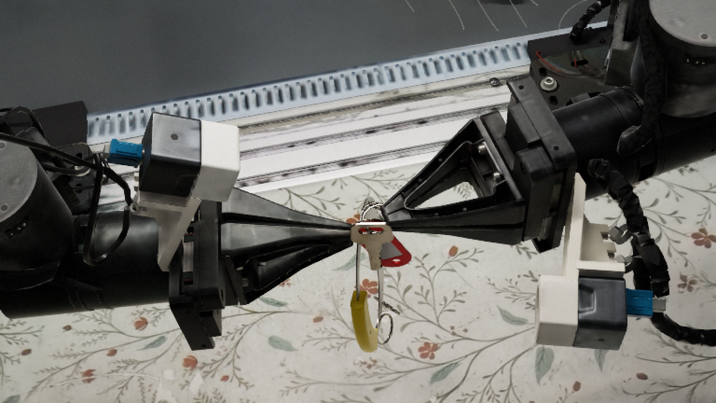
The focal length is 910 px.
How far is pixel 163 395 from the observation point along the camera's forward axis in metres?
0.71

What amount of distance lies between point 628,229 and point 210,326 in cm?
23.7

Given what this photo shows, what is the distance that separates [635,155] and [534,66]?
340 mm

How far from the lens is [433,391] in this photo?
0.70 m

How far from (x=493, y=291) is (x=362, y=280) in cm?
10.8

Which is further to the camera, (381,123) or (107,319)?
(381,123)

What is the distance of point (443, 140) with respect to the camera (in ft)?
2.72

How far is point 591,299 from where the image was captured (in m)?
0.48

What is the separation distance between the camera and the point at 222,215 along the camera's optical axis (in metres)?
0.52

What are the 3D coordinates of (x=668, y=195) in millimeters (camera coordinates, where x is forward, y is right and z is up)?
(776, 265, 5)

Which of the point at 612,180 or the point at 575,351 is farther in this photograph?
the point at 575,351

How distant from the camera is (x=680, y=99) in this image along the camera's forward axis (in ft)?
1.60

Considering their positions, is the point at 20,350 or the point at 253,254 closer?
the point at 253,254

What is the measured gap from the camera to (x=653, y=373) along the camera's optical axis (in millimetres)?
690

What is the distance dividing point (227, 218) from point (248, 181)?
0.31m

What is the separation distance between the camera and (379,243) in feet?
1.76

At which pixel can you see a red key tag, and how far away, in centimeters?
(381, 254), 55.2 centimeters

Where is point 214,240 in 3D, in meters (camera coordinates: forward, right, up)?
(0.504, -0.079, -0.021)
